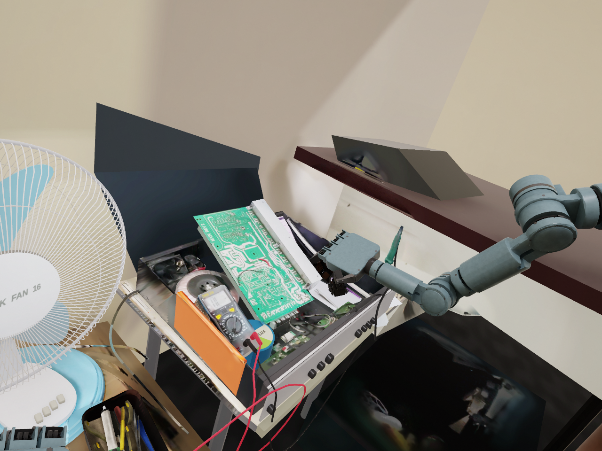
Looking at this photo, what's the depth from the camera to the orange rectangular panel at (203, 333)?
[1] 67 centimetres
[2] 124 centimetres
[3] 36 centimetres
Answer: [1]
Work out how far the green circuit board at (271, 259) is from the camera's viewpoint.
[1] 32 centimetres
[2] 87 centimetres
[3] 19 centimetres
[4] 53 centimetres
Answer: [2]
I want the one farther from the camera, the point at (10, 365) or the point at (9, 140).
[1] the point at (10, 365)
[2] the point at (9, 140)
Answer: [1]
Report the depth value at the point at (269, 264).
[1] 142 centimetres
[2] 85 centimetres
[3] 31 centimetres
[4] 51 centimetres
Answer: [2]
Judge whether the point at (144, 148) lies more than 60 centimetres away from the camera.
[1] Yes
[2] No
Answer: [1]
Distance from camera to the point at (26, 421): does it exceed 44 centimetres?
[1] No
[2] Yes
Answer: [2]
